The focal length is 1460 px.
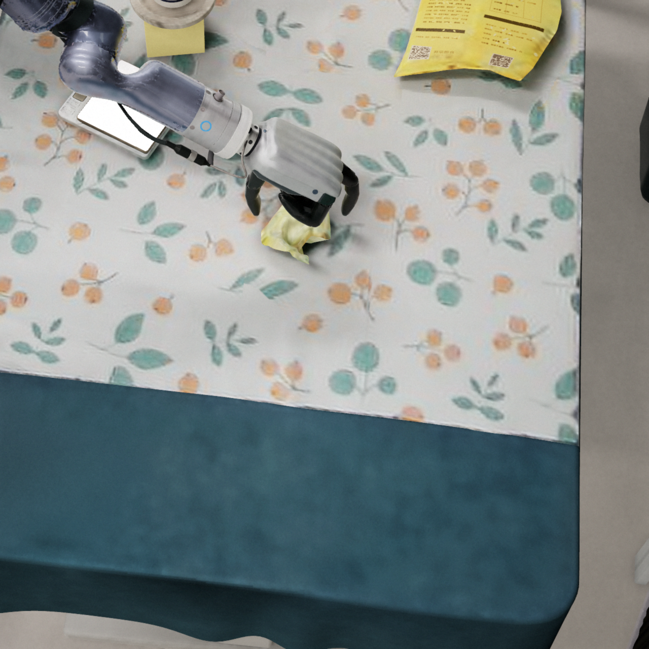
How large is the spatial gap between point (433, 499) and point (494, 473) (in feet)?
0.236

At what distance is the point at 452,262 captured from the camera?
1656 mm

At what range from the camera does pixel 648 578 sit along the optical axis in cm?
223.7

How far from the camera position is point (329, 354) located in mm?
1595

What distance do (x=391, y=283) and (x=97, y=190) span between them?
1.162 feet

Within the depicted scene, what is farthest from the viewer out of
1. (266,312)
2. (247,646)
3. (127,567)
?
(247,646)

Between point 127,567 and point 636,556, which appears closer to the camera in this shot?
point 127,567

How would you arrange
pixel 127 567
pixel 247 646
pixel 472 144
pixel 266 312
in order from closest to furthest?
pixel 127 567, pixel 266 312, pixel 472 144, pixel 247 646

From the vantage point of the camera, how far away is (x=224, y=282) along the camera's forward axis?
64.15 inches

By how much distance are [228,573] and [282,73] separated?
0.625 m

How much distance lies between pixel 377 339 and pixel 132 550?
0.353 m

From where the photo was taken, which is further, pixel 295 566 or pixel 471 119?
pixel 471 119

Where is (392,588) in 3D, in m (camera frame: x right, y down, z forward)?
(0.069, 0.267, 1.480)

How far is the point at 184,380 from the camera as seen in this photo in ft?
5.163

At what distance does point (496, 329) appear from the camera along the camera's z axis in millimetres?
1619

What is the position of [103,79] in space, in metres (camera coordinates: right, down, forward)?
(-0.216, -0.239, 1.430)

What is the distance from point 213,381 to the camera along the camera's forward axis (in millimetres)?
1575

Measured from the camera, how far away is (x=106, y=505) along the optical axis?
150.6cm

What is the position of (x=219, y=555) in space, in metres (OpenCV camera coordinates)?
(-0.107, 0.235, 1.487)

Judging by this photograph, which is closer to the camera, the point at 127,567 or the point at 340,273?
the point at 127,567

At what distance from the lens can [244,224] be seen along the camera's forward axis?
1.665 meters

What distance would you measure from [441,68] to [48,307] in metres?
0.545

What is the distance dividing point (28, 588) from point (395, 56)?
764mm
